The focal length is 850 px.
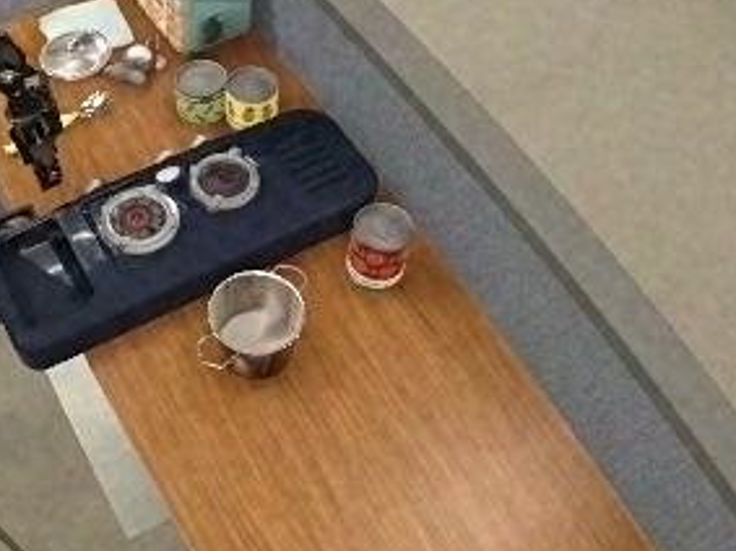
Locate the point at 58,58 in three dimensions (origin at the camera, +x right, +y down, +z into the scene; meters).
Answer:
(-0.401, -0.291, 1.046)

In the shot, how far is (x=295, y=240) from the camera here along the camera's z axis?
0.905 m

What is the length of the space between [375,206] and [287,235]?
0.098m

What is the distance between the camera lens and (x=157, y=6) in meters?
1.097

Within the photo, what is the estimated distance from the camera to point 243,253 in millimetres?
873

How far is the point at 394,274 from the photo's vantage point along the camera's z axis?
89.9 cm

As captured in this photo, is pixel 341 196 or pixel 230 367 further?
pixel 341 196

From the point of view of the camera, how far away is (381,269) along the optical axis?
0.882m

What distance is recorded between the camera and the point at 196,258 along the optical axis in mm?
861

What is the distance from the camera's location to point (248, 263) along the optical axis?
88.7cm

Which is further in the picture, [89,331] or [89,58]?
[89,58]

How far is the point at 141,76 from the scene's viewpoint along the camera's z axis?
1033 mm

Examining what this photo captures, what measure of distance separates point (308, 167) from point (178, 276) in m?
0.202

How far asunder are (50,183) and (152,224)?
13.9 cm

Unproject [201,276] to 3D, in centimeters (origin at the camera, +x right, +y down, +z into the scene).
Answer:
(-16.9, 0.1, 85.6)

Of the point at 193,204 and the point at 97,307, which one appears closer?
the point at 97,307

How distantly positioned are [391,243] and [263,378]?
0.620ft

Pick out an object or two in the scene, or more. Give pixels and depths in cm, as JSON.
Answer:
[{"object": "red tomato soup can", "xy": [381, 269], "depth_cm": 88.2}, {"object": "dark blue toy stove", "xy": [92, 250], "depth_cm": 85.1}, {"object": "silver metal pot", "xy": [266, 344], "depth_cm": 86.9}, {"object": "light blue cloth", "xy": [110, 16], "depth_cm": 111.1}]
